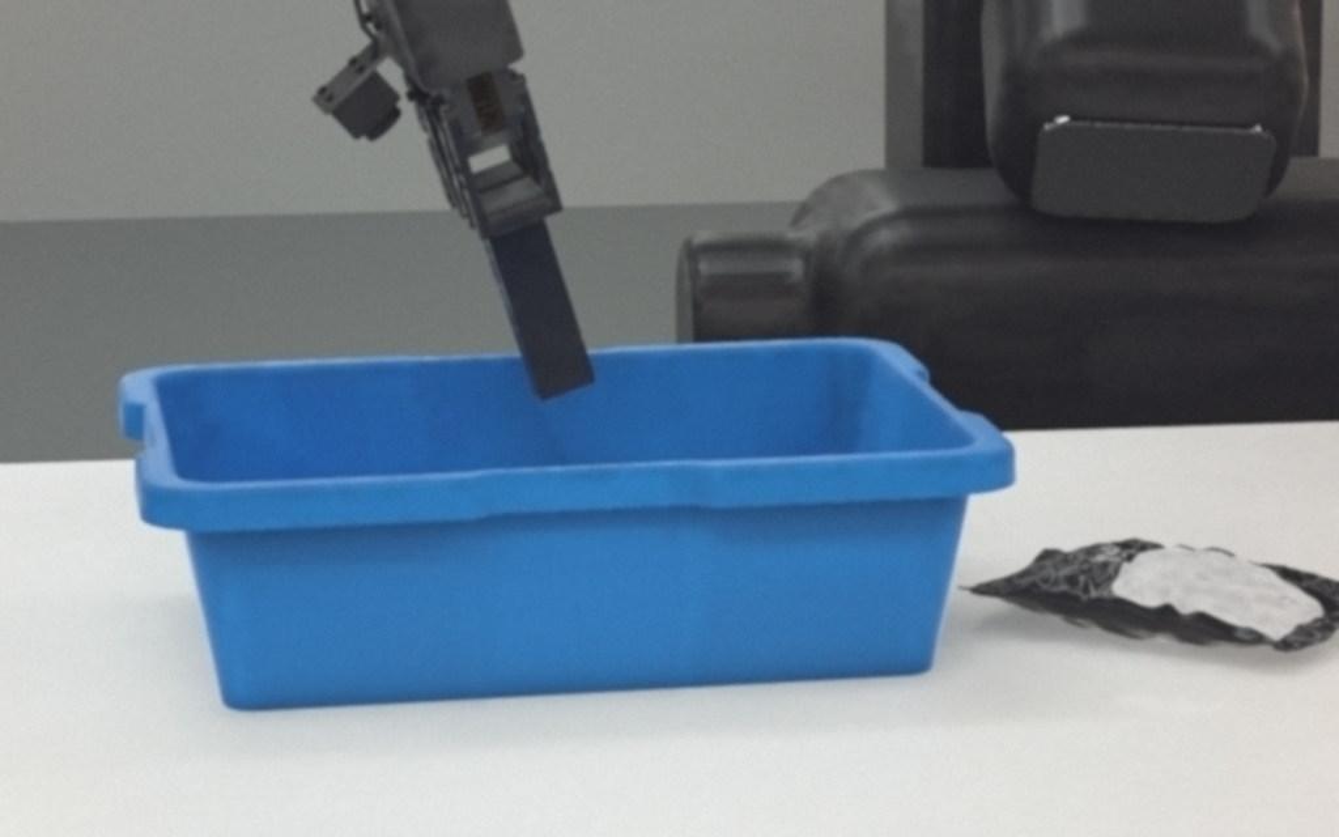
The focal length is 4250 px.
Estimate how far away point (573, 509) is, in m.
1.500
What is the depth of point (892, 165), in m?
2.325
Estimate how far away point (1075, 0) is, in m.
2.037
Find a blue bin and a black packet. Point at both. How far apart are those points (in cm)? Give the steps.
Blue bin: pixel (485, 485), depth ≈ 149.1 cm
Black packet: pixel (1168, 583), depth ≈ 158.6 cm
Difference in the image plane ≈ 25.4 cm
Depth difference = 158.6 − 149.1 = 9.5 cm
Distance = √(difference in the image plane² + depth difference²) = √(25.4² + 9.5²) = 27.1 cm
